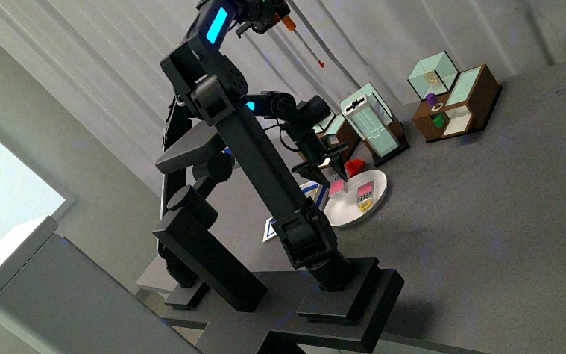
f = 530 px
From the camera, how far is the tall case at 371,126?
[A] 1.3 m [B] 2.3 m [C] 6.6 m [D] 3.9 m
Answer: A
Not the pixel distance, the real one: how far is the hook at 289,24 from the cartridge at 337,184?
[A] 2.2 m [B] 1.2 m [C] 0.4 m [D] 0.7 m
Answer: C
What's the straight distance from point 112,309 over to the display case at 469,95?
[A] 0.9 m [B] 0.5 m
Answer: A
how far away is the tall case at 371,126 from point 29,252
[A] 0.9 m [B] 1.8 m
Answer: A
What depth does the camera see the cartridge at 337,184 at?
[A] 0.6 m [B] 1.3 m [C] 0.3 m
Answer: B
